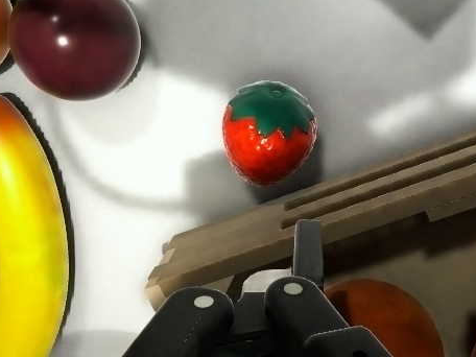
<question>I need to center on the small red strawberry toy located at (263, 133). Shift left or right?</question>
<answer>left</answer>
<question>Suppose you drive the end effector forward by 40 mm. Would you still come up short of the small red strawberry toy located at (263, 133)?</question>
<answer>yes</answer>
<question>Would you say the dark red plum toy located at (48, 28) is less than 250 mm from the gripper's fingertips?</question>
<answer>yes</answer>
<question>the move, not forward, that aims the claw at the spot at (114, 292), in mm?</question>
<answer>left by 139 mm, then down by 89 mm</answer>
